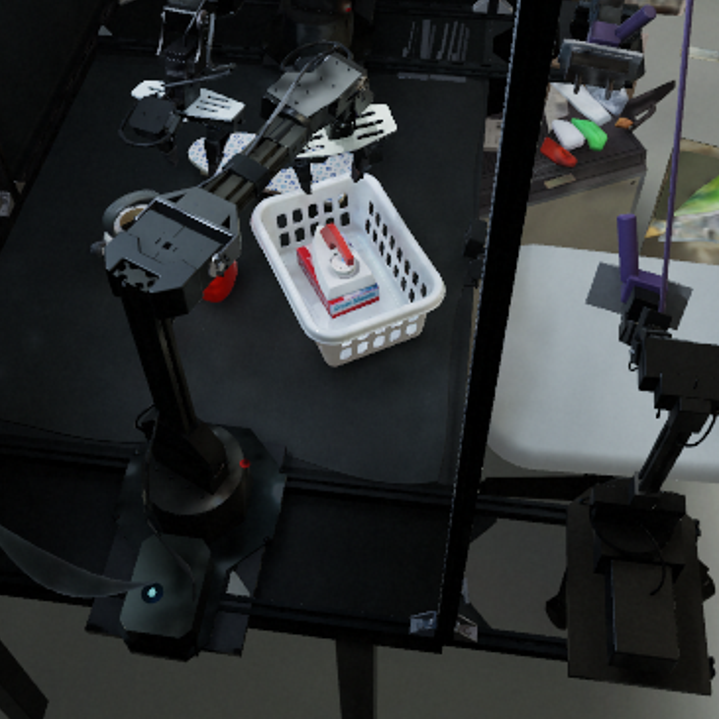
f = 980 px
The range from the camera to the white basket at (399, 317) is 4 feet.
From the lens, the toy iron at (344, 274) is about 5 feet away.
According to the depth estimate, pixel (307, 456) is 4 feet from the camera.
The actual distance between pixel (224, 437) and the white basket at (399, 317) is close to 1 foot.
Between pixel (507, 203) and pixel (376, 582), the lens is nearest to pixel (507, 203).
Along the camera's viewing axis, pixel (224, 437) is 4 feet out.
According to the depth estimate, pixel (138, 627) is 4 feet from the camera.
